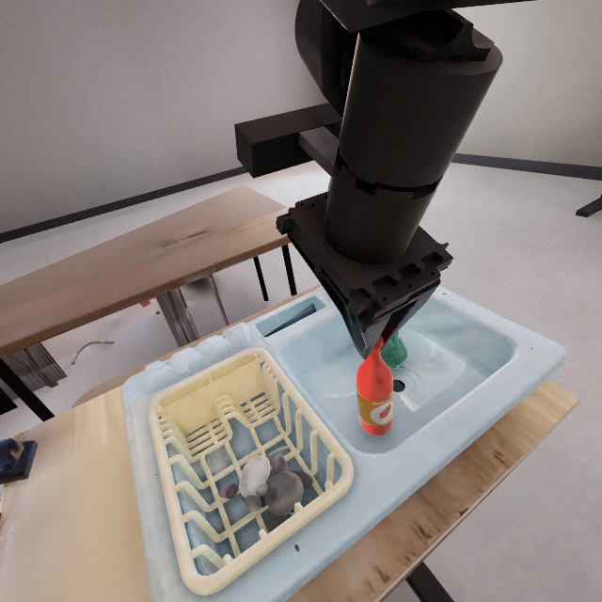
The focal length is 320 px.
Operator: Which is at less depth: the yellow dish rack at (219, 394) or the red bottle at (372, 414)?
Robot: The red bottle.
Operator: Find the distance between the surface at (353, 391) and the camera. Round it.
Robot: 38 cm.
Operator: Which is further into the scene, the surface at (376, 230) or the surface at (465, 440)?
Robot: The surface at (465, 440).
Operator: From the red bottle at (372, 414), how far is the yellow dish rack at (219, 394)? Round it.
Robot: 16 cm.
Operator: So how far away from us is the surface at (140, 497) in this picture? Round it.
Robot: 25 cm.
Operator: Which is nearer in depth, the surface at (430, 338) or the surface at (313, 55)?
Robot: The surface at (313, 55).
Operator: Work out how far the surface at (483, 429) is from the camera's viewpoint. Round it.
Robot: 26 cm.
